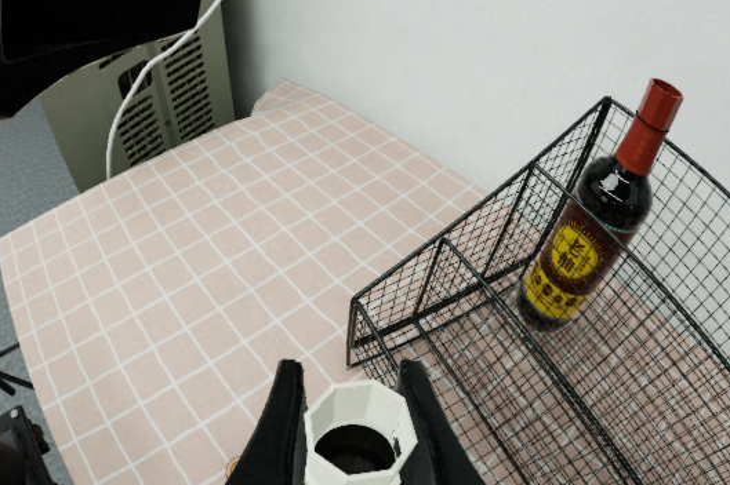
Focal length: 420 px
Taken left-right from the claw, the black wire rack @ (605, 102) is located 216 millimetres right.
Measured at the fingertips, my distance to the seasoning bottle @ (623, 196) is 232 millimetres.
Relative to the camera, the black wire rack @ (605, 102) sits at a depth of 273 millimetres.
